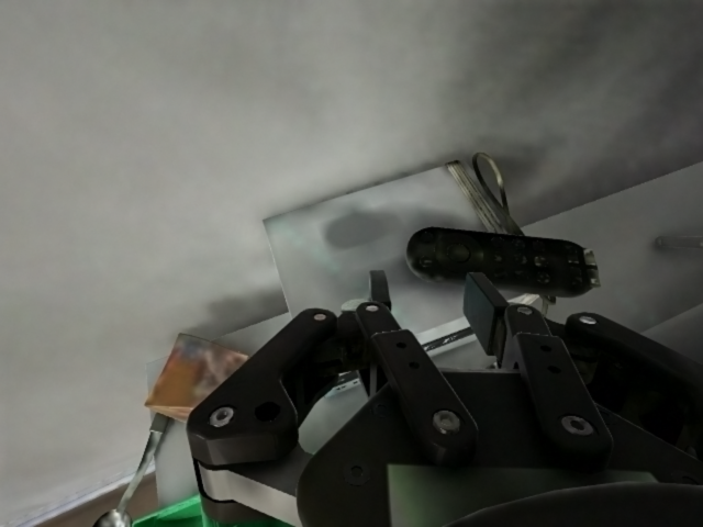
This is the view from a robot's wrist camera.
Depth to the black remote control located at x=500, y=259, please. Report lengths in centimeters.
21.3 centimeters

Along the viewing direction, how far away is the spot at pixel x=95, y=227 (centimeters)?
19.9 centimeters

Give me the difference in range between the spot at pixel x=611, y=137 and the metal spoon located at x=110, y=519, the first being farther. Report lengths in centimeters.
12.6 centimeters

How far into the scene is the spot at pixel x=649, y=223, counting from the camera (centimeters)?
37.4 centimeters

